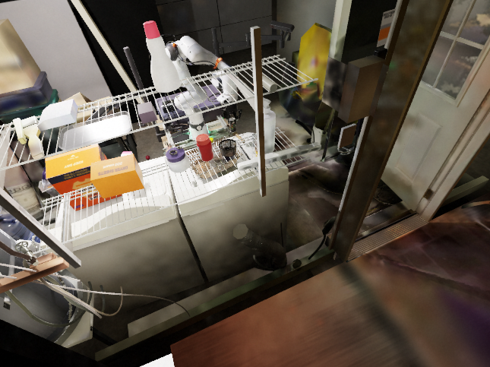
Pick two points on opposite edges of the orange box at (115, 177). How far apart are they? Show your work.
Actual size ≈ 16.0 cm
Edge pixels: (111, 158), (120, 194)
Apparent size = √((120 − 111)² + (194 − 158)²) = 37 px
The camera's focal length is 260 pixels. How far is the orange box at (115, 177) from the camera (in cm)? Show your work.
Distance from the camera = focal length × actual size ÷ apparent size = 260 × 16.0 ÷ 37 = 112.4 cm
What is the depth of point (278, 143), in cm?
331.2
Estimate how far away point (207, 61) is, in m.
1.66
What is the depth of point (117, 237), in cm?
144.0
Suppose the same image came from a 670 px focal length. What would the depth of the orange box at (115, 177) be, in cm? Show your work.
Distance from the camera = focal length × actual size ÷ apparent size = 670 × 16.0 ÷ 37 = 289.7 cm
